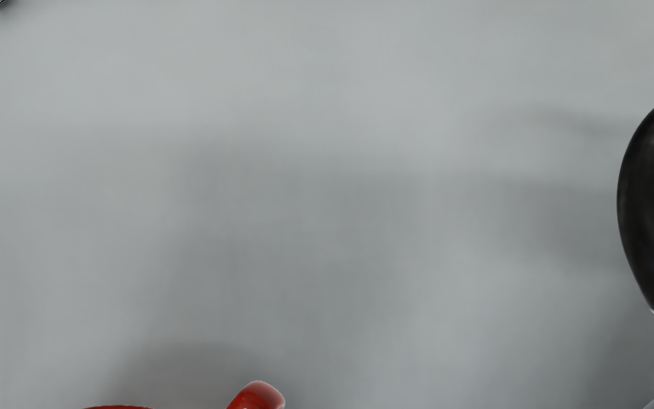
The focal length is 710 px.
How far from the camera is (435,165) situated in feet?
1.039

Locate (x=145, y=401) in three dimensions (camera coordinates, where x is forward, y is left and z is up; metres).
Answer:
(0.265, 0.068, -0.074)

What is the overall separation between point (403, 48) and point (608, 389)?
0.178 m

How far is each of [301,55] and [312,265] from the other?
10.6 centimetres

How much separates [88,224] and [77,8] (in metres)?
0.115

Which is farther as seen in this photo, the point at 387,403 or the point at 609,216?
the point at 609,216

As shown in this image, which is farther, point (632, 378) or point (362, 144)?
point (362, 144)

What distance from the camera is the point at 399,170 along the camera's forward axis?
0.314 meters

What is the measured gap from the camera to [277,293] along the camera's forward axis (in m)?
0.287

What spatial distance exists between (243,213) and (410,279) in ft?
0.247

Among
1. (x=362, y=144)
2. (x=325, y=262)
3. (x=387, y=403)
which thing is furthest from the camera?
(x=362, y=144)

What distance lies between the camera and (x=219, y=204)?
30.2cm

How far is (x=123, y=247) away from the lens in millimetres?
291

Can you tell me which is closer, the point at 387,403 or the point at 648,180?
the point at 648,180

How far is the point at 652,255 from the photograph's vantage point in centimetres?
18.9

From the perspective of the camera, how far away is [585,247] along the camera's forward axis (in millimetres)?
304

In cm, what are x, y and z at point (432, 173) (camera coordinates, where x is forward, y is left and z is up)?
(31.5, -4.7, 1.4)

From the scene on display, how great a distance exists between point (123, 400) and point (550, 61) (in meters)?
0.248

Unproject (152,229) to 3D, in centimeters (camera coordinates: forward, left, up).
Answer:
(29.5, 7.3, -1.0)

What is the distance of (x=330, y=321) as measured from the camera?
283 millimetres

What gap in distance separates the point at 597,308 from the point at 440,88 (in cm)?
12.1

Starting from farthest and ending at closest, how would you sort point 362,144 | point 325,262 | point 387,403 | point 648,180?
point 362,144 → point 325,262 → point 387,403 → point 648,180

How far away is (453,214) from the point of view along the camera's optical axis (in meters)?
0.307
